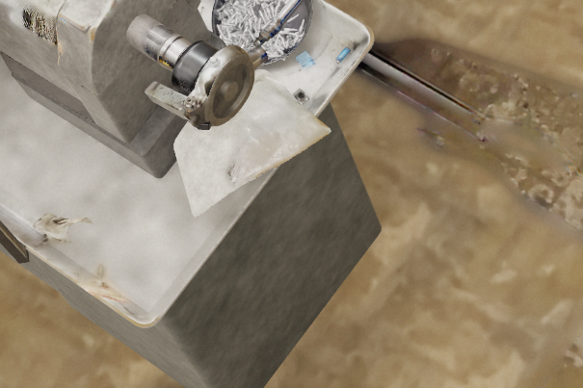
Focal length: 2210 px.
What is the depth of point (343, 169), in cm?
441.4
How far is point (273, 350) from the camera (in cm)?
458.0
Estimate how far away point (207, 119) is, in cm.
361.7
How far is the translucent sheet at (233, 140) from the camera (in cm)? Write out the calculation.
Real span ~ 26.0 cm
Edges: (181, 175), (296, 99)
Span in the image = sqrt((296 - 181)**2 + (175 - 99)**2) = 138 px
Depth = focal length * real span / span in the image = 2210 * 26.0 / 138 = 416.4 cm
